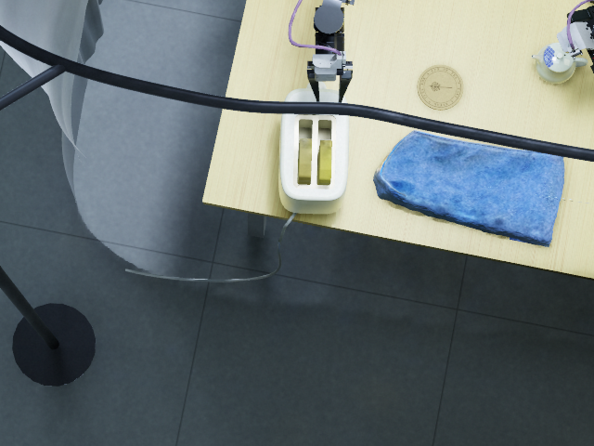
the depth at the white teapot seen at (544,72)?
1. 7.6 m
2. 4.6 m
2
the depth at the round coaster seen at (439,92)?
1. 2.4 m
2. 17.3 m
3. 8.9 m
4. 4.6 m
4
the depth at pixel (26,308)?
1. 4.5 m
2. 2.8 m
1
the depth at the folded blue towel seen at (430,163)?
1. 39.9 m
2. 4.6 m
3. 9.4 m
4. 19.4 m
2
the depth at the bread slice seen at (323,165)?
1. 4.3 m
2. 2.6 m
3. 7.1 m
1
